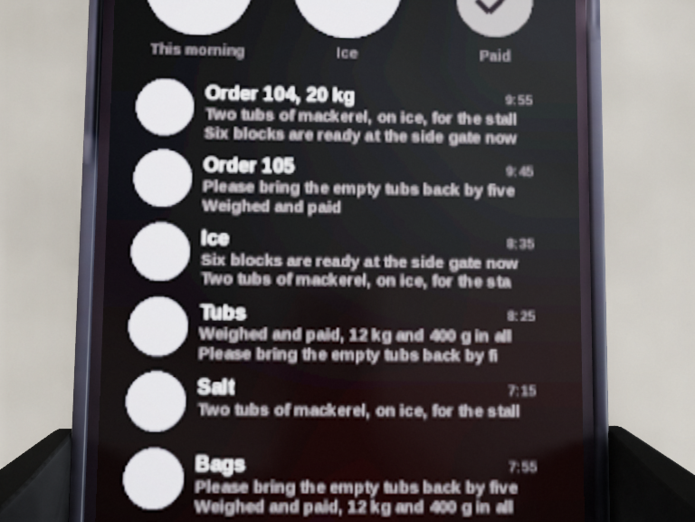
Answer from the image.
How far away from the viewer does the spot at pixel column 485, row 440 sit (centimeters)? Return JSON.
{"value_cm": 10.3}
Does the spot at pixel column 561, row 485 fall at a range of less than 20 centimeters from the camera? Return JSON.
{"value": true}
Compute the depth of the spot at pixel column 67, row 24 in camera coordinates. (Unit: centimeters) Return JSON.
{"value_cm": 17.9}
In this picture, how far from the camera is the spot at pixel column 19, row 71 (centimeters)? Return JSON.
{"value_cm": 17.7}
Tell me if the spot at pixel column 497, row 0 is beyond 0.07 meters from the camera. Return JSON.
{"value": true}
